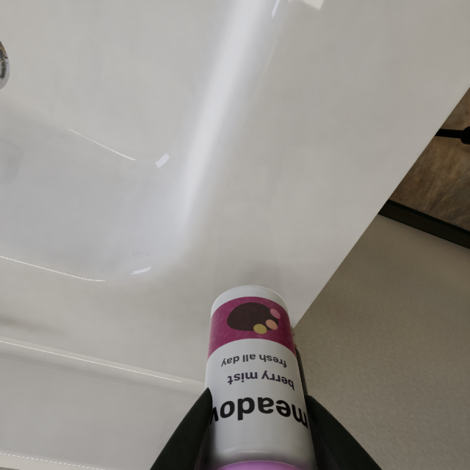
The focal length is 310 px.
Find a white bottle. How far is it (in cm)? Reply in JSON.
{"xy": [250, 372], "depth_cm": 11.1}
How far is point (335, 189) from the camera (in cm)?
16.8
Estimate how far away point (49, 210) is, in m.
0.230
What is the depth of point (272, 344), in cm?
12.3
